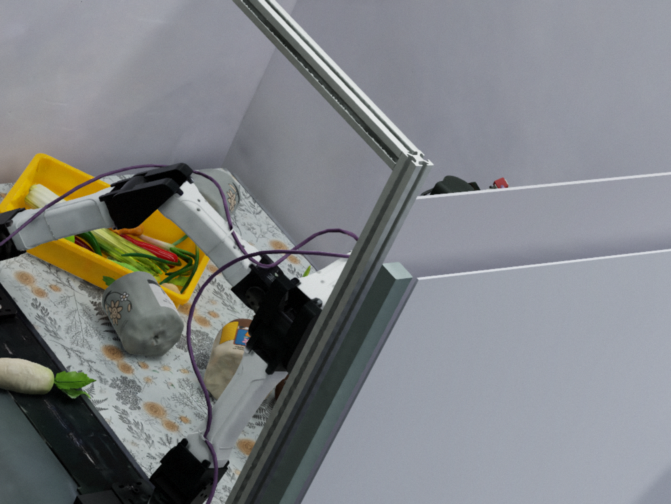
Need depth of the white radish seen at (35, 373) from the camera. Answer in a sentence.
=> The estimated depth of the white radish seen at (35, 373) from the camera is 3.80 m.
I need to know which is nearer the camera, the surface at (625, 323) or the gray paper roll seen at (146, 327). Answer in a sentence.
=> Comparing how far the surface at (625, 323) and the gray paper roll seen at (146, 327) are from the camera, the nearer is the surface at (625, 323).
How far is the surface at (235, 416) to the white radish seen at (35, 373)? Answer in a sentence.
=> Between the surface at (235, 416) and the white radish seen at (35, 373), the distance is 0.42 m.
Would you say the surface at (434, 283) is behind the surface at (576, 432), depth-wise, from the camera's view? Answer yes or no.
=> No
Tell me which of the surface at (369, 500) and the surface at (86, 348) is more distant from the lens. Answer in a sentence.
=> For the surface at (369, 500) versus the surface at (86, 348), the deeper object is the surface at (86, 348).
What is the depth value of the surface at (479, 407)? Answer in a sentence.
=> As far as I can tell, the surface at (479, 407) is 3.15 m from the camera.
